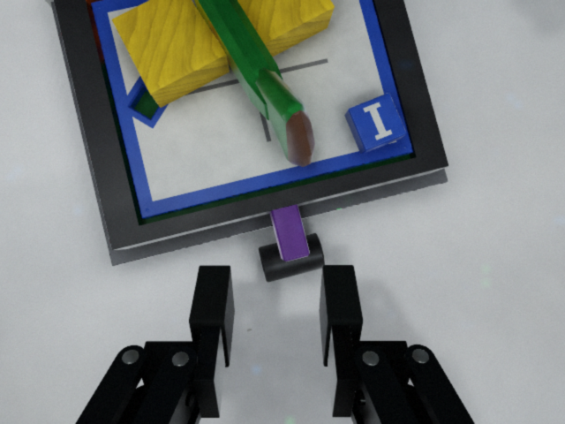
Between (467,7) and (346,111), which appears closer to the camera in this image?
(346,111)

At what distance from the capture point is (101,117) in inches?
6.49

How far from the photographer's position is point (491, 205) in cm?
21.8

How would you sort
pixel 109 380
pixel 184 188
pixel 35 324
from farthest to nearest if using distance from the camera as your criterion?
1. pixel 35 324
2. pixel 184 188
3. pixel 109 380

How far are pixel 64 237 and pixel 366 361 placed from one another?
16.0 centimetres

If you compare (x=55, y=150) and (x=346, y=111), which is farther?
(x=55, y=150)

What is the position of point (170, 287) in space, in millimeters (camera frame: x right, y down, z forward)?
(-50, 34, 208)

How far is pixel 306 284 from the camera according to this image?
212mm

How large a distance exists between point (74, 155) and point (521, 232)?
20.7 cm

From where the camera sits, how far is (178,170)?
165mm

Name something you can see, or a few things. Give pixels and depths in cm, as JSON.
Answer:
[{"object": "blue block", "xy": [381, 126], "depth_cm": 16.2}, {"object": "green toy", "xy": [231, 33], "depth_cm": 14.5}]

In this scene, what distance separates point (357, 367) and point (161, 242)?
112 mm

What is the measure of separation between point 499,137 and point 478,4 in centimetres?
6.4

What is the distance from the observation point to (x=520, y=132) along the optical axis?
221mm

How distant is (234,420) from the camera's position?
0.21 m

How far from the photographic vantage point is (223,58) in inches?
6.09

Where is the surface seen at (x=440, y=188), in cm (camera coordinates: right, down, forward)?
(7.4, -1.1, 21.8)

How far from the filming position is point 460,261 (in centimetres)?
21.6
